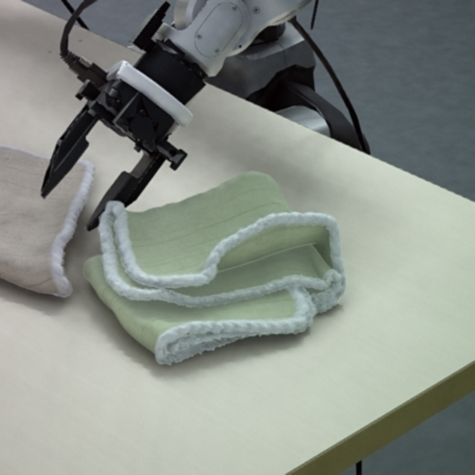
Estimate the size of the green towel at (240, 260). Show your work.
Actual size ≈ 17.7 cm
Endpoints: (96, 292), (341, 239)
Apparent size = sqrt((341 - 96)^2 + (292 - 239)^2) = 251 px
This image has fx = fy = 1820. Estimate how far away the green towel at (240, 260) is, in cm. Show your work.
Distance from the camera = focal length * actual size / apparent size = 1820 * 17.7 / 251 = 128.3 cm
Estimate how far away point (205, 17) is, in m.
1.325
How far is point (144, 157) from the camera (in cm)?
135.9
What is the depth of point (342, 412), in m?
1.185
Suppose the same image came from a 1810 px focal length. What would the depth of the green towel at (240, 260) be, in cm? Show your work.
Distance from the camera = focal length * actual size / apparent size = 1810 * 17.7 / 251 = 127.6 cm
